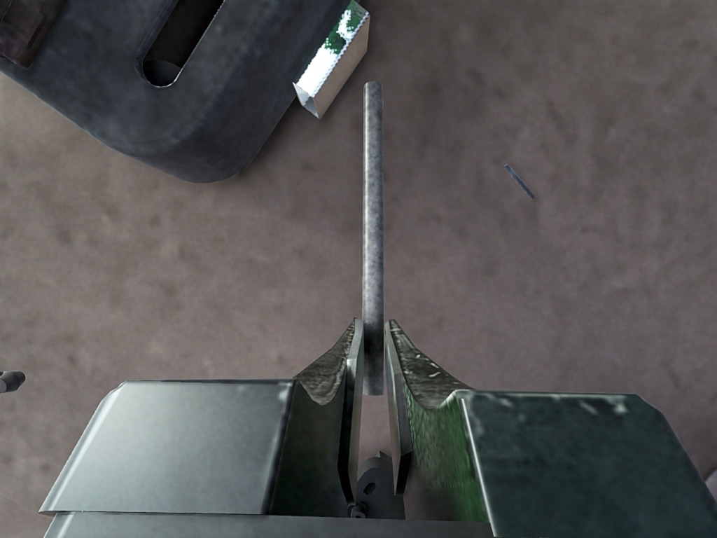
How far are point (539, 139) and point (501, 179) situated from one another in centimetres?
3.5

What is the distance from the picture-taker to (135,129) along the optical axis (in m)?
0.139

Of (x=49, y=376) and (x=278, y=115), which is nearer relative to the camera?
(x=278, y=115)

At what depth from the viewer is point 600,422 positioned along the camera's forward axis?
0.031m

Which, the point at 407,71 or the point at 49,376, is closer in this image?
the point at 407,71

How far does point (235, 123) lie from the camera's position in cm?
15.8

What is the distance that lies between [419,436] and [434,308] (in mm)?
169

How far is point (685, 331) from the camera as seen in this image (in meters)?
0.234

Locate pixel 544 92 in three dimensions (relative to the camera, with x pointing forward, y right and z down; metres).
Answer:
(0.209, 0.120, -0.113)

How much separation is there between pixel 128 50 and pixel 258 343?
0.173 m

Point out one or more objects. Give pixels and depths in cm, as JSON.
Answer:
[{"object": "small offcut", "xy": [344, 47], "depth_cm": 16.7}, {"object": "thin gray metal rod", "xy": [370, 183], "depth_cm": 15.6}]

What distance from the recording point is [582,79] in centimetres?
20.8

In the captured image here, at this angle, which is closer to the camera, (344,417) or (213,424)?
(213,424)

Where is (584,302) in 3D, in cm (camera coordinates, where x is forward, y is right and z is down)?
(22.9, 16.0, 2.4)

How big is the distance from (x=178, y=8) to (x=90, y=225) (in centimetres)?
14.7

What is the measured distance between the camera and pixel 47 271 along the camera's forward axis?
218mm

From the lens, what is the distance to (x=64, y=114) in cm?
14.0

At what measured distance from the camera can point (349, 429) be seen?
0.266ft
